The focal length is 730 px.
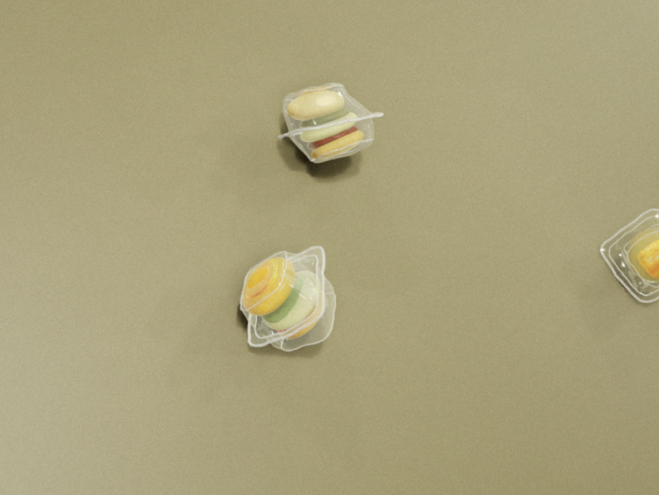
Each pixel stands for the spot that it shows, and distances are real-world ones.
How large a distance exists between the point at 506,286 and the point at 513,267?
0.041 feet

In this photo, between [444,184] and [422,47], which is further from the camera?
[422,47]

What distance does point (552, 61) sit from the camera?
0.45 m

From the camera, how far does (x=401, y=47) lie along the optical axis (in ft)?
1.31

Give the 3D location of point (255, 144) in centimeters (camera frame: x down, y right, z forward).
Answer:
(-4.7, -3.4, 33.7)

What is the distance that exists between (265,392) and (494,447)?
0.11 meters

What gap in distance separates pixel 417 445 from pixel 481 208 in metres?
0.13

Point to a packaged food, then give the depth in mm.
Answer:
(316, 115), 315 mm

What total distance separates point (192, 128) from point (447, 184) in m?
0.13

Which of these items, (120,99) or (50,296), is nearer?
(50,296)

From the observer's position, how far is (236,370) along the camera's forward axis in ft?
0.96

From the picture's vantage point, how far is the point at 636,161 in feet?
1.47

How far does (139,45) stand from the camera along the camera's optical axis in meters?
0.33

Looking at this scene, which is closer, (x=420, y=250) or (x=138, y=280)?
(x=138, y=280)

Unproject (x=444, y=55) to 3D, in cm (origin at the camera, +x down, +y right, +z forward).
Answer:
(-10.7, 6.4, 41.2)

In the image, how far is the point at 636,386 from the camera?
378 mm

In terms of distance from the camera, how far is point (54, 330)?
0.27m

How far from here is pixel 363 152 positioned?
0.36 metres
